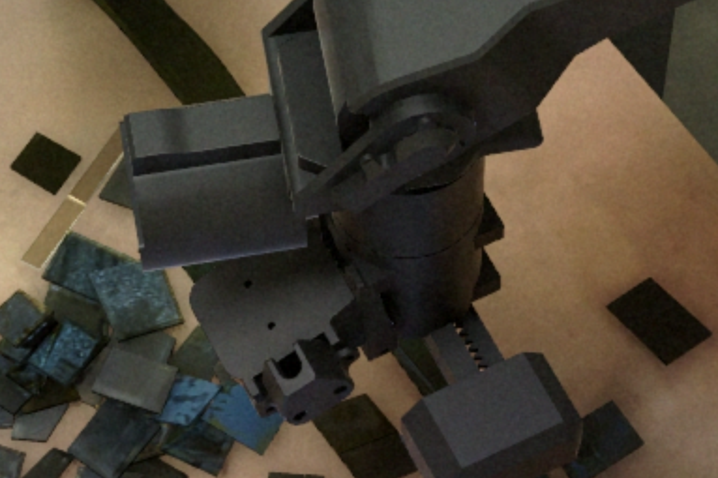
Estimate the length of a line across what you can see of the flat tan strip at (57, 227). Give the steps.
Real size ≈ 3.8 cm
Edge pixels: (30, 266), (76, 201)
Apparent size = √((76 - 30)² + (266 - 201)²) = 80 px
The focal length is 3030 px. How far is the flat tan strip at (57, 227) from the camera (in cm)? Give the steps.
Distance = focal length × real size / apparent size = 3030 × 3.8 / 80 = 143.9 cm
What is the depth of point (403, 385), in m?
1.329
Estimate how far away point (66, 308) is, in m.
1.340
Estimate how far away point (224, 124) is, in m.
1.063
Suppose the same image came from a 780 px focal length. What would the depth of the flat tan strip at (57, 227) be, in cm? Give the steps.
Distance = focal length × real size / apparent size = 780 × 3.8 / 80 = 37.0 cm
